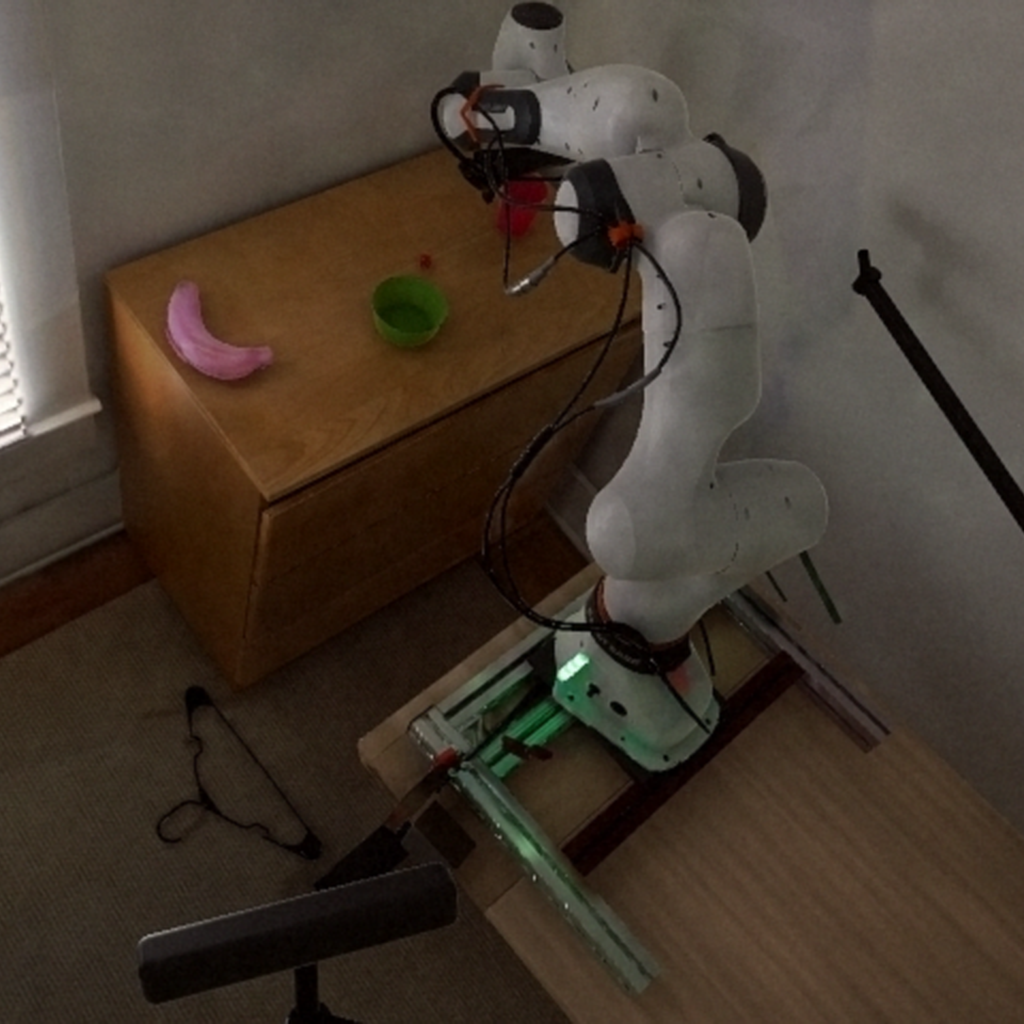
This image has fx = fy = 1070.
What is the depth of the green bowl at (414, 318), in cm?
168.3
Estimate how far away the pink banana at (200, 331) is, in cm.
166.6
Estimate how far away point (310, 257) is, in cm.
174.0
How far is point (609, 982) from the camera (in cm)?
119.6
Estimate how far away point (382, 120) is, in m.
1.77
